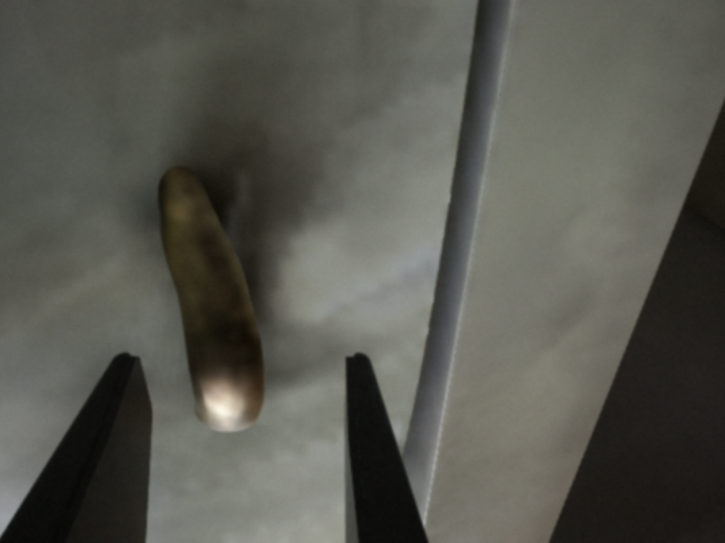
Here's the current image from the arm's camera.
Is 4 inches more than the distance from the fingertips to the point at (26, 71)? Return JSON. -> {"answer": true}
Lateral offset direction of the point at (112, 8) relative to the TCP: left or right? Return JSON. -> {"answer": "left"}
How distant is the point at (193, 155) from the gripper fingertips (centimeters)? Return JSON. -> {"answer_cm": 3.1}
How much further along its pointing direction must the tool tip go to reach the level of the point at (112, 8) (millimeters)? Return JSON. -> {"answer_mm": 9}
